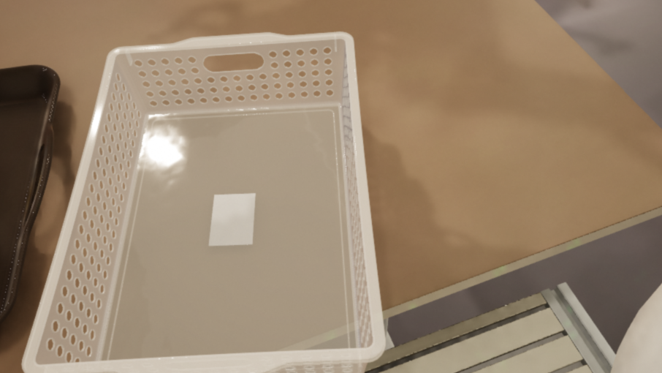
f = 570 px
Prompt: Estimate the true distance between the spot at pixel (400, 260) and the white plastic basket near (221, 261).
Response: 142 millimeters.

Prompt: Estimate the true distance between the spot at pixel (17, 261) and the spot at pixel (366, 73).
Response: 353 millimeters.

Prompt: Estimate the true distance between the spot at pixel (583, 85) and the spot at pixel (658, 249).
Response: 1085 millimeters.

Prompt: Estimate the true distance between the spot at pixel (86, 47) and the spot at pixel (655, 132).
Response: 578 millimeters.

